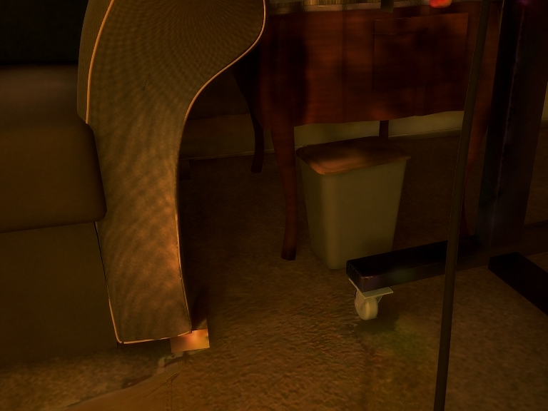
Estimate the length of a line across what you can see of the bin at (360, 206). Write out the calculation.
Physical size ≈ 20.5 cm
Opposite edges: (306, 213), (397, 215)
Size in the image = √((397 - 306)² + (215 - 213)²) = 91 px
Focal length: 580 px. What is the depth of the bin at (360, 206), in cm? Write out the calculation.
Distance = focal length × physical size / size in the image = 580 × 20.5 / 91 = 130.7 cm
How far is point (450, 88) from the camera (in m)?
1.24
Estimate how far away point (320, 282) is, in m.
1.26
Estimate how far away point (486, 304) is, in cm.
116.4
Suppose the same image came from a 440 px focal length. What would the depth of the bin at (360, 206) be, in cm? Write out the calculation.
Distance = focal length × physical size / size in the image = 440 × 20.5 / 91 = 99.1 cm
